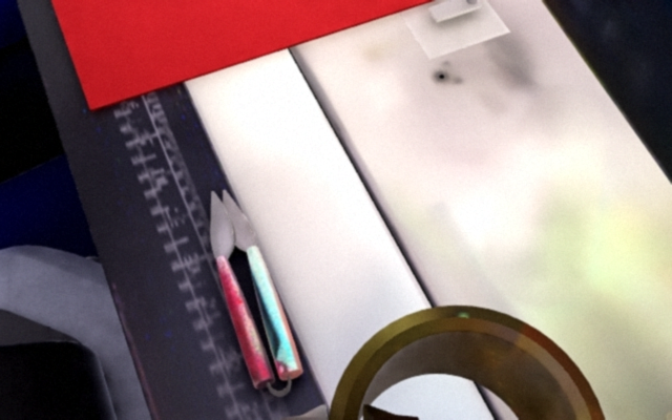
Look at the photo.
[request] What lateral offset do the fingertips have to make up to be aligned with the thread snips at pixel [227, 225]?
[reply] Left 1.9 inches.
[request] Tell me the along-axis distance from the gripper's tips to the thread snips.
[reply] About 4.7 inches.
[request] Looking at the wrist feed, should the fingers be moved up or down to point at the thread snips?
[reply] Up.
